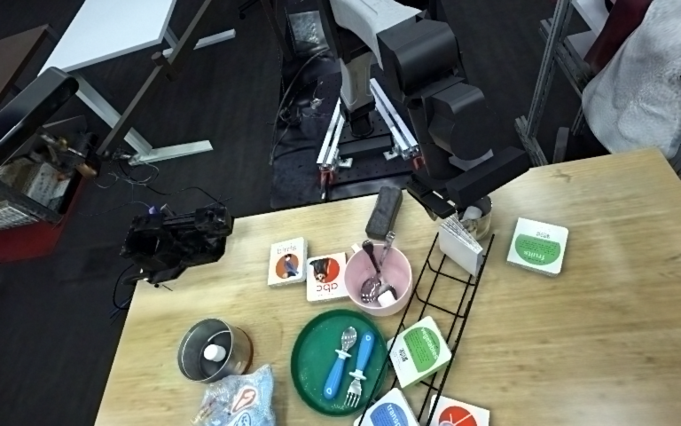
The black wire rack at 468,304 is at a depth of fifty-seven centimetres.
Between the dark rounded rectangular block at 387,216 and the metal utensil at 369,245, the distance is twelve centimetres.
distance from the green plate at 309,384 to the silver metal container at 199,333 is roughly twenty-four centimetres
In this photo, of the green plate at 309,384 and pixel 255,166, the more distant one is pixel 255,166.
